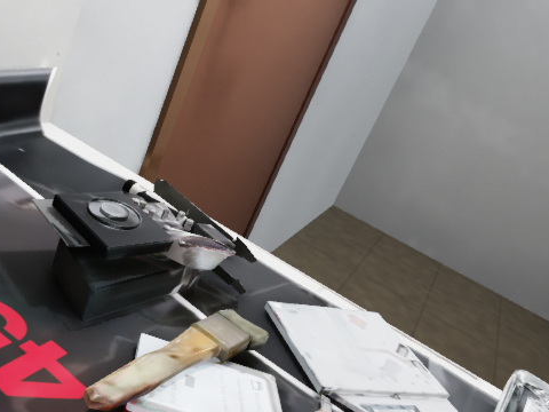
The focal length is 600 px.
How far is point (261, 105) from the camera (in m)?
1.396
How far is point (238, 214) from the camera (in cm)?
169.7
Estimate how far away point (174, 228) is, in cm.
49.6
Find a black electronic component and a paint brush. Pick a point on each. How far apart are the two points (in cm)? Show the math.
Black electronic component: at (94, 216), depth ~ 43.8 cm
Paint brush: at (221, 330), depth ~ 42.4 cm
Gap in the image plane ~ 12.2 cm
Depth gap = 43.8 - 42.4 = 1.4 cm
Straight-line distance = sqrt(gap in the image plane**2 + depth gap**2) = sqrt(12.2**2 + 1.4**2) = 12.3 cm
